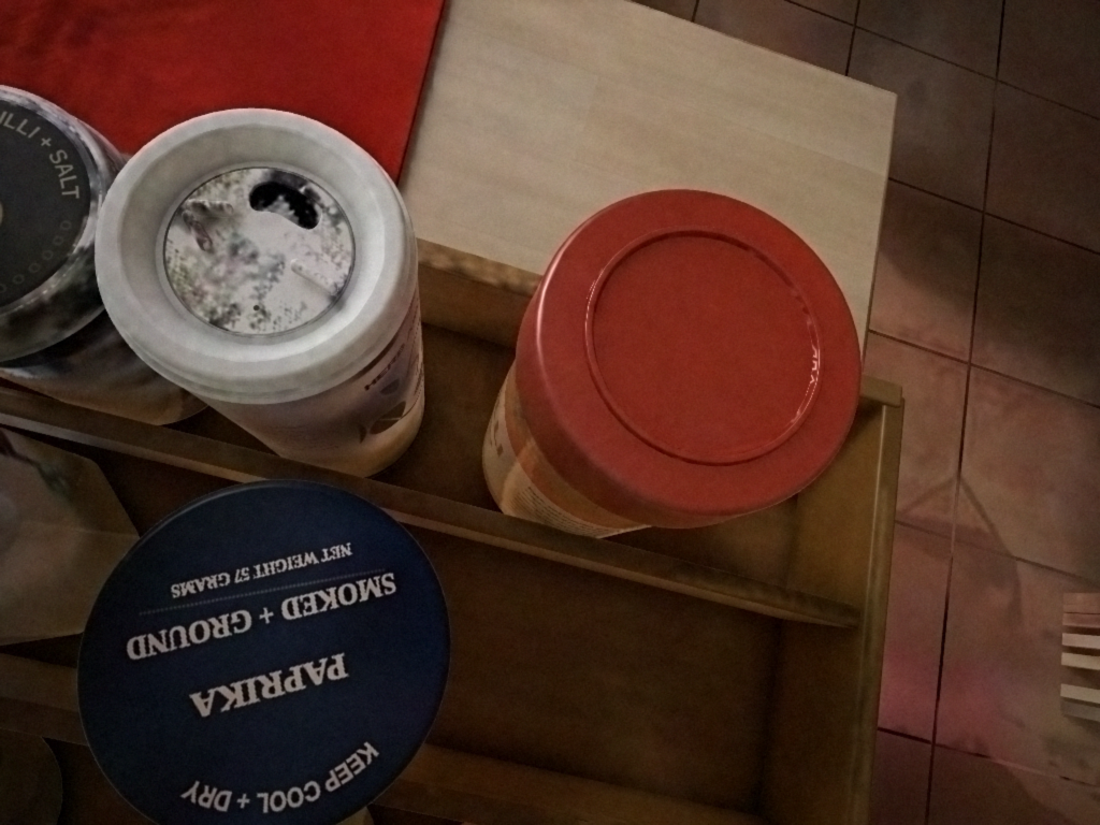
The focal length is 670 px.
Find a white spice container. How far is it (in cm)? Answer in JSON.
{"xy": [302, 280], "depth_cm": 10.8}
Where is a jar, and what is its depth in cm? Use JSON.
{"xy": [226, 712], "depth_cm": 9.2}
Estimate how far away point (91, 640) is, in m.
0.091
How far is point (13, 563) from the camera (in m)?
0.136
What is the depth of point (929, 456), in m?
1.277
